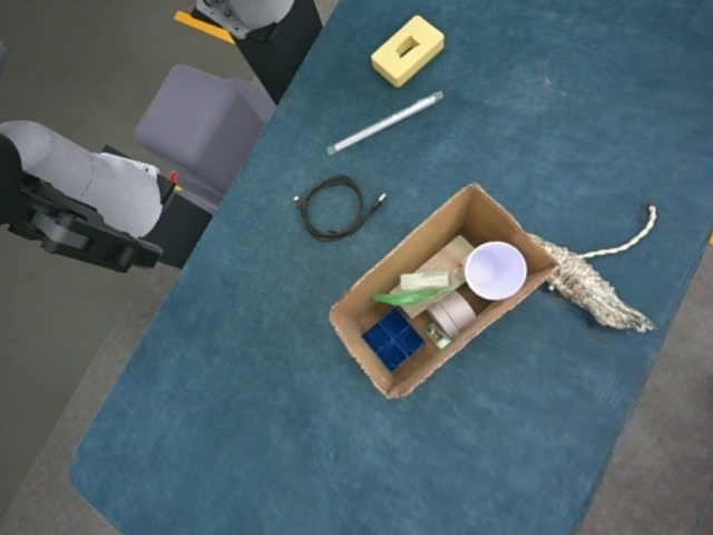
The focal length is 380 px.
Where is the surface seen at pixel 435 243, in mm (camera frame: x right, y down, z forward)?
(113, -35, 546)

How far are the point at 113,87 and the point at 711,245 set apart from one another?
2541mm

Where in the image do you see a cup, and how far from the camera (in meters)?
(487, 274), 0.540 meters

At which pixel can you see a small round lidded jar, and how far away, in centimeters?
[458, 304], 51.7 centimeters

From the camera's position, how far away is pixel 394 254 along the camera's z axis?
17.81 inches

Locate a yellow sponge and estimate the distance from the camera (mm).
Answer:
[394,74], 641 mm

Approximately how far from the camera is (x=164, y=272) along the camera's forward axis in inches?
61.86

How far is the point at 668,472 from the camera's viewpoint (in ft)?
3.607

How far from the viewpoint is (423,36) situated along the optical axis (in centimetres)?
64.5

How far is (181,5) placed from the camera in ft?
6.139

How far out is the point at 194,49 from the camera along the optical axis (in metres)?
1.792

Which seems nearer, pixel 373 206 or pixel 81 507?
pixel 373 206

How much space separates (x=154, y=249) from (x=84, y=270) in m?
1.693

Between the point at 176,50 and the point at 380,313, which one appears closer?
the point at 380,313

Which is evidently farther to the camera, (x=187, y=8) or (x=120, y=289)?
(x=187, y=8)

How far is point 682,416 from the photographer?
1.120m

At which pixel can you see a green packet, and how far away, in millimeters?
(408, 295), 478 millimeters

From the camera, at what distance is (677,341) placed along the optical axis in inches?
45.70

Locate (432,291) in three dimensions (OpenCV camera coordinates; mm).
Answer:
(96, 30, 476)

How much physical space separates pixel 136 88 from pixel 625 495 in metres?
2.504

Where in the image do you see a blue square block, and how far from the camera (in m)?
(384,341), 0.575 m

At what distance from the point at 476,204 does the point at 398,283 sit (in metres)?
0.172
